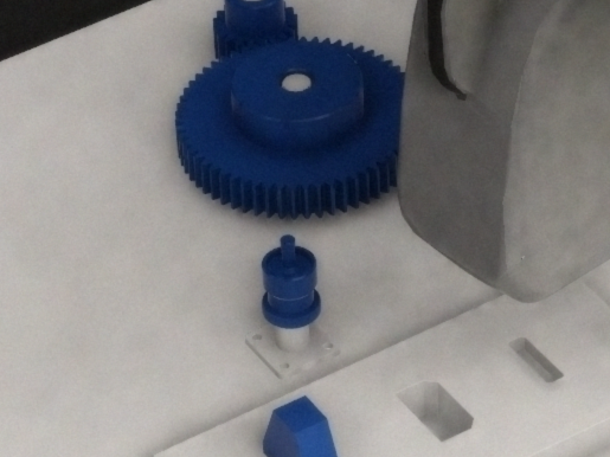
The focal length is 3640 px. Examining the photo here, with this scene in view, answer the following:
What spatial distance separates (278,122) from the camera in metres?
0.91

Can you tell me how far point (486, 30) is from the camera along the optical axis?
68.6cm

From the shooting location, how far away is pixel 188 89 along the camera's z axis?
93.7 cm

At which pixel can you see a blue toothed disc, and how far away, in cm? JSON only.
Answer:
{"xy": [252, 148], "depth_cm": 91.8}

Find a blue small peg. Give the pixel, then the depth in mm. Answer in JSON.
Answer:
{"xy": [305, 456], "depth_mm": 819}

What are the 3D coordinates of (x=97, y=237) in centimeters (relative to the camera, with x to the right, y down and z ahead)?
(-5.2, 0.2, 91.1)

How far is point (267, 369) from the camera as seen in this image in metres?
0.87

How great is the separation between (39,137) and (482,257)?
0.839ft

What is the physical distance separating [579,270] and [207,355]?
17.5 centimetres

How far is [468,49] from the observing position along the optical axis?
0.69 metres

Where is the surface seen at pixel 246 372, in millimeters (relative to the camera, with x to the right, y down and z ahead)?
(-14, 34, 871)

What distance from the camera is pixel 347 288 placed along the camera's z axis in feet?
2.93

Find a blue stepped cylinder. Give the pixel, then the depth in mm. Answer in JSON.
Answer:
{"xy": [288, 269], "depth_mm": 859}

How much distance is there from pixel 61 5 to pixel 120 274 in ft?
0.40

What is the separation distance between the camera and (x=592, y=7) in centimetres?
68.2

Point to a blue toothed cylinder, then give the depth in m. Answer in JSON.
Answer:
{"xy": [269, 14], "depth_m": 0.948}

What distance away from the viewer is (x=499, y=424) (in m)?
0.84

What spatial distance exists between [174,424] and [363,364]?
47mm
